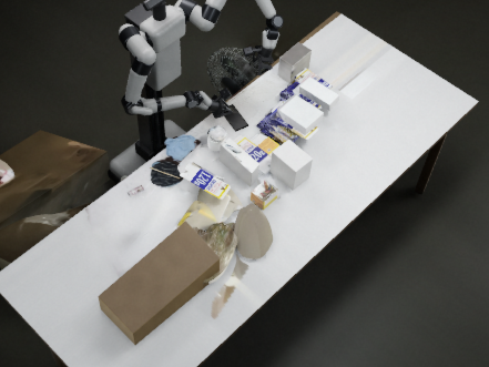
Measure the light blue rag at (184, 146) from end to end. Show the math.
Real span ≈ 14.0 cm
Opposite edges: (166, 151), (195, 144)
Span in pixels = √((195 - 166)² + (151 - 144)²) = 30 px
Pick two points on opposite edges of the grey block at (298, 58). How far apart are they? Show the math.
Real span ≈ 20.6 cm
Opposite edges: (278, 76), (310, 49)
Span in pixels = √((310 - 278)² + (76 - 49)²) = 42 px
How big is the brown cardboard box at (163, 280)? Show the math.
Real span ≈ 49.7 cm
Opposite edges: (114, 323), (207, 243)
Span in pixels = √((207 - 114)² + (323 - 243)²) = 123 px
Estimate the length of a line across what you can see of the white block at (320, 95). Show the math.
Real span ≈ 18.9 cm
Opposite edges: (301, 83), (335, 104)
Span in pixels = √((335 - 301)² + (104 - 83)²) = 40 px
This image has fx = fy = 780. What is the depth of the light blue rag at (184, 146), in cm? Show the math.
Distance = focal length · real span / span in pixels = 780 · 14.0 / 30 = 364.0 cm
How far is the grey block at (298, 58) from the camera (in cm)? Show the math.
Distance = focal length · real span / span in pixels = 780 · 20.6 / 42 = 382.6 cm
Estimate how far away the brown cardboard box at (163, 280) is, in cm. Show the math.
Distance = focal length · real span / span in pixels = 780 · 49.7 / 123 = 315.2 cm
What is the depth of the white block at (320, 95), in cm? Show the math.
Distance = focal length · real span / span in pixels = 780 · 18.9 / 40 = 368.5 cm
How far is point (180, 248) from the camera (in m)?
3.245
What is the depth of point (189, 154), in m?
3.685
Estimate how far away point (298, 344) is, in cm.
394.2
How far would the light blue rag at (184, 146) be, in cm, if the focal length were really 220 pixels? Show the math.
Distance = focal length · real span / span in pixels = 220 · 14.0 / 30 = 102.7 cm
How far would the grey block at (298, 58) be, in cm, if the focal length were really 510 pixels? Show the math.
Distance = focal length · real span / span in pixels = 510 · 20.6 / 42 = 250.1 cm
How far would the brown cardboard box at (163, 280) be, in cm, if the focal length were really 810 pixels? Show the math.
Distance = focal length · real span / span in pixels = 810 · 49.7 / 123 = 327.3 cm
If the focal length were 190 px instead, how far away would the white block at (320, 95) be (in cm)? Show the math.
Distance = focal length · real span / span in pixels = 190 · 18.9 / 40 = 89.8 cm
